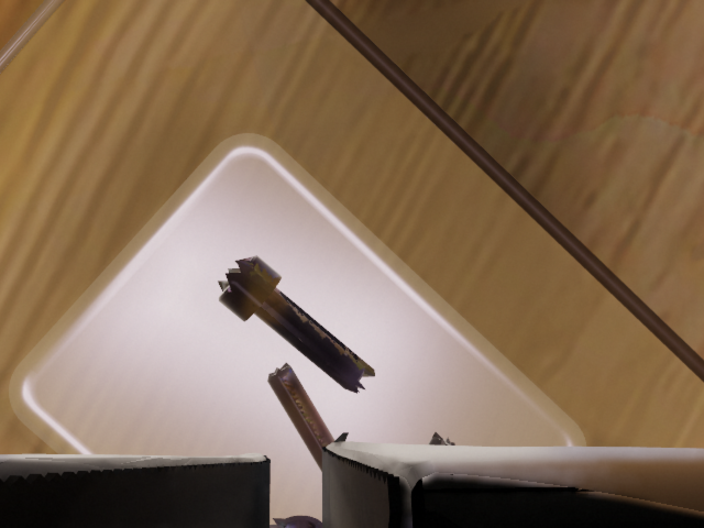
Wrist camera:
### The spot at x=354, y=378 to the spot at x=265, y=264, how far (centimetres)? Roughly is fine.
3 cm

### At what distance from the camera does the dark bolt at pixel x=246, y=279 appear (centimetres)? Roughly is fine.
11 cm

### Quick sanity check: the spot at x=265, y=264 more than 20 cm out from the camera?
No

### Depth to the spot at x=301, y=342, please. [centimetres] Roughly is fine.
12 cm

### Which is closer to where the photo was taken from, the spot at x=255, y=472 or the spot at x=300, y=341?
The spot at x=255, y=472

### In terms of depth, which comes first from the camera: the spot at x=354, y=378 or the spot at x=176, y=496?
The spot at x=176, y=496

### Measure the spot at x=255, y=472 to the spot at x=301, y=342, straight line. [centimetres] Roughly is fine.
5 cm

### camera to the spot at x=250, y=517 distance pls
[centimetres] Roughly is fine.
6 cm

